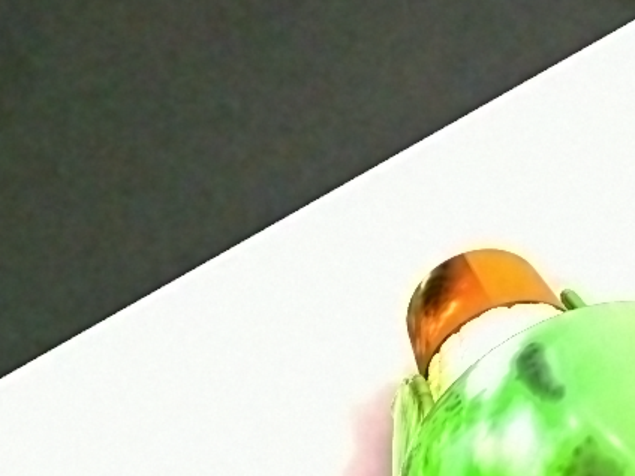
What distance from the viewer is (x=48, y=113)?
10.60 inches

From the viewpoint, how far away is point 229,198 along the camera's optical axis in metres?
0.239

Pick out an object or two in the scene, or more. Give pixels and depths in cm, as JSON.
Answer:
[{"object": "toy corn", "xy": [569, 457], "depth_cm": 11.9}]

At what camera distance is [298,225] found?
21.9 cm

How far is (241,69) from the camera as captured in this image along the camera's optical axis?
0.266m

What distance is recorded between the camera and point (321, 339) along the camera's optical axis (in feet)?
0.655

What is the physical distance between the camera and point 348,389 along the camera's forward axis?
0.191 meters

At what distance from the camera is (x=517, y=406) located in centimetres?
12.5

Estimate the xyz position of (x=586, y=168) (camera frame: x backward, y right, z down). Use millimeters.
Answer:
(-214, 45, -12)

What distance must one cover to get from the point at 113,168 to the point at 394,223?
64 mm

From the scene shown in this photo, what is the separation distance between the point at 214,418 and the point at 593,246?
0.064 meters

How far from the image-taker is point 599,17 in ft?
0.833

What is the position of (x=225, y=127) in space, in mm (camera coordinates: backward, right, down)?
(-254, -17, -21)

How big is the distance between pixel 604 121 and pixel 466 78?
3.6cm
